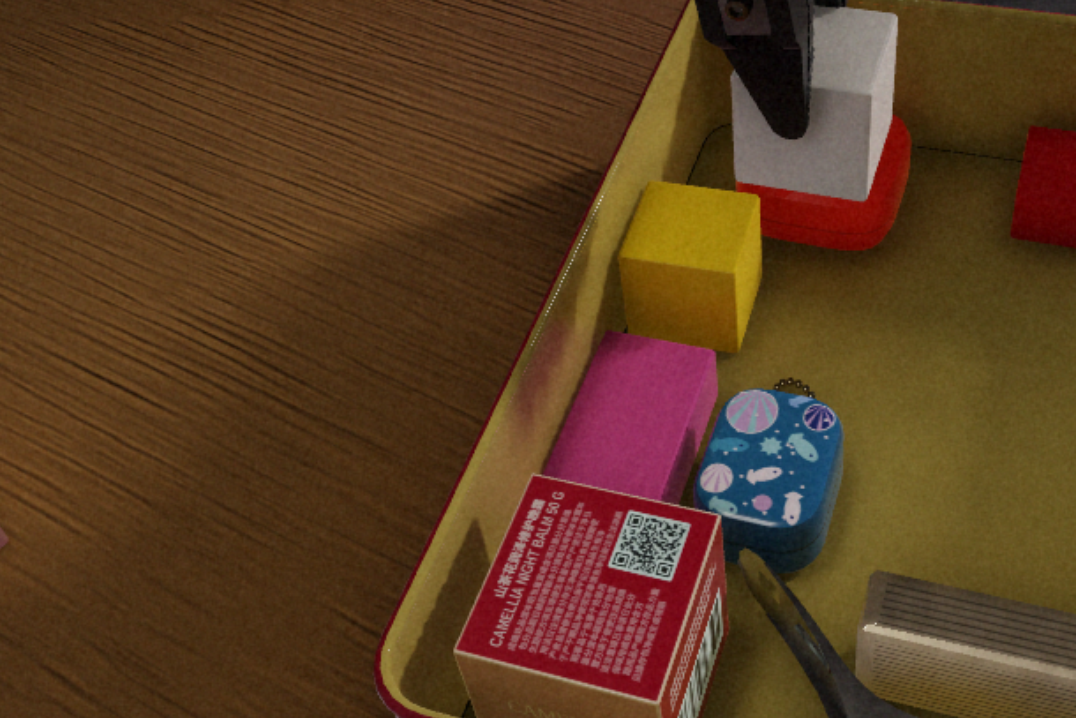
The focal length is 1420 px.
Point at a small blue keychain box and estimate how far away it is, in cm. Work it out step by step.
Position in the image: (761, 505)
Edge pixels: (703, 456), (839, 490)
Apparent size = sqrt((839 - 703)**2 + (490 - 456)**2) = 140 px
Actual size ~ 3.4 cm
Depth = focal length * actual size / apparent size = 1420 * 3.4 / 140 = 34.5 cm
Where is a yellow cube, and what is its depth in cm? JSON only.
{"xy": [678, 247], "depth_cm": 36.7}
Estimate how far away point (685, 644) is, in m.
0.279
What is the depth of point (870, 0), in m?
0.401
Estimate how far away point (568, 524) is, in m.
0.293
